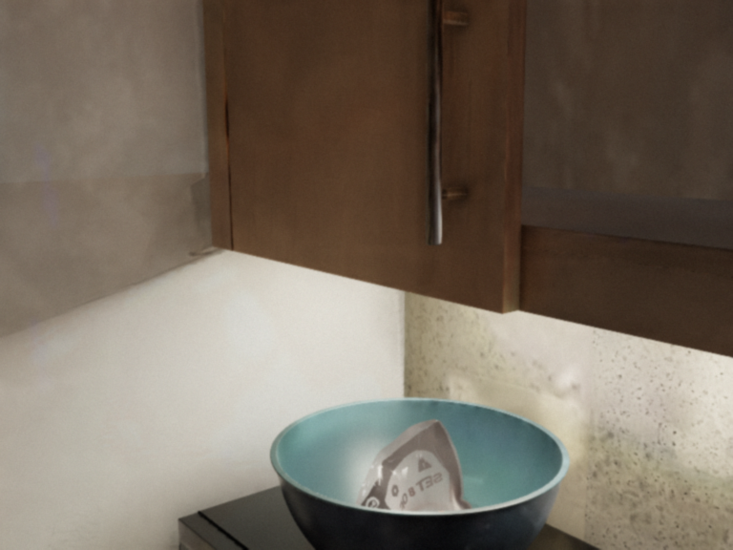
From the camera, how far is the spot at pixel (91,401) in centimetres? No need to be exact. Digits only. 90
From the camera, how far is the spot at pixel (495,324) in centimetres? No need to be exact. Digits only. 104
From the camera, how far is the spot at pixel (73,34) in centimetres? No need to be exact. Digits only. 83
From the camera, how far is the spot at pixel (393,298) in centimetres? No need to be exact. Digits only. 116
